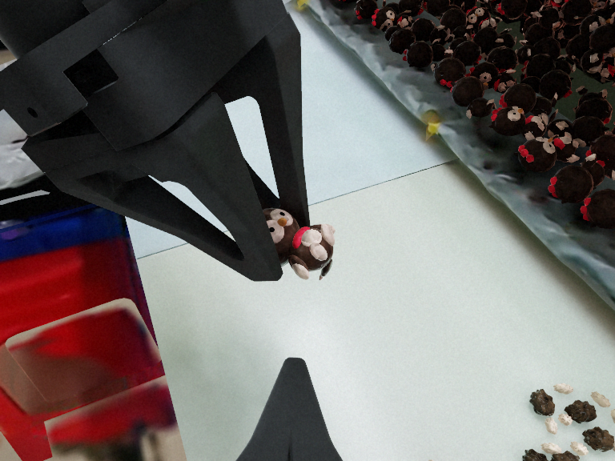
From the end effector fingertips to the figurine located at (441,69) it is 0.31 metres.
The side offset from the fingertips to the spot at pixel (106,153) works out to 0.05 metres to the left.
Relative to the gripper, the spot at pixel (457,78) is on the right.
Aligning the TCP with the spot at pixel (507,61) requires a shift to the right.
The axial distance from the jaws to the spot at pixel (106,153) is 0.03 metres.
